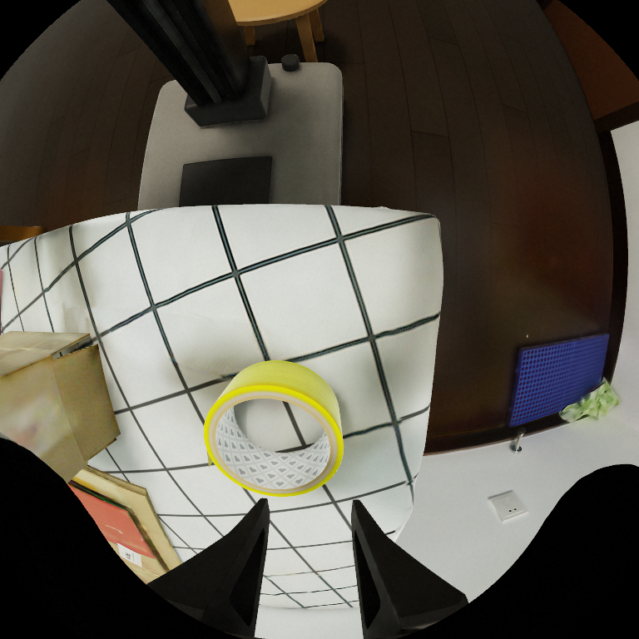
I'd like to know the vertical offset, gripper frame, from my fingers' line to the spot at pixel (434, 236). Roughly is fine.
I'd say 13 centimetres up.
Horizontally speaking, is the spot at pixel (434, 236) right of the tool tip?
yes
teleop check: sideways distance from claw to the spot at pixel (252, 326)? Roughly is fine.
My estimate is 4 centimetres to the left.
